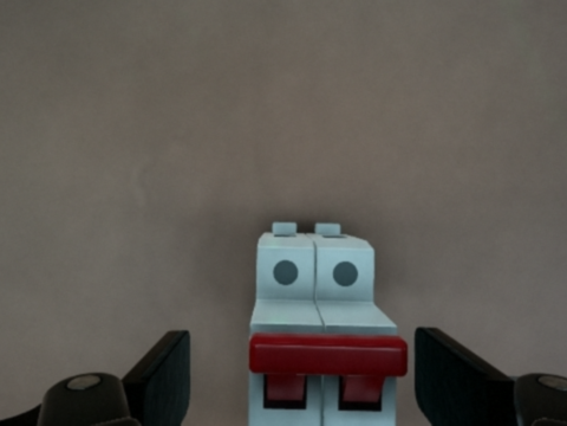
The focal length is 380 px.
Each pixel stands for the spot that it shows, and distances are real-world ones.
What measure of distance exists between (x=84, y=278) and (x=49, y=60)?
0.096m

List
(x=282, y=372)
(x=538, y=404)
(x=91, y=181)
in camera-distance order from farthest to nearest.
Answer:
(x=91, y=181) → (x=282, y=372) → (x=538, y=404)

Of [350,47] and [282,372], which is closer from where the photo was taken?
[282,372]

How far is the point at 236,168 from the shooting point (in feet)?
0.539

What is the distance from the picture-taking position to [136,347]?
163 mm

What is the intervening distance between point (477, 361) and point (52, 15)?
0.661 ft

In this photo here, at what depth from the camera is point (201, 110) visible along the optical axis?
16.4 centimetres

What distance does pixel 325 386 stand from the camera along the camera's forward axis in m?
0.091

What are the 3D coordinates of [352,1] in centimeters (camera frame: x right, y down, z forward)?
(3.0, -9.2, 16.6)

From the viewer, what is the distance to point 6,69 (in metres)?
0.163

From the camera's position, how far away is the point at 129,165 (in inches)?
6.44

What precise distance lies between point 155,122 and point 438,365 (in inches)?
5.51

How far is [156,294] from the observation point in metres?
0.163

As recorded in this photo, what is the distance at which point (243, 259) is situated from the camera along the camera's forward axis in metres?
0.164

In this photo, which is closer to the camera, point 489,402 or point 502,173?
point 489,402

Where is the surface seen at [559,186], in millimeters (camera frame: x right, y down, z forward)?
(119, -12, 166)

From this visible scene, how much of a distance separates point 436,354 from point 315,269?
3.9 centimetres

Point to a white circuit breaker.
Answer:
(357, 349)
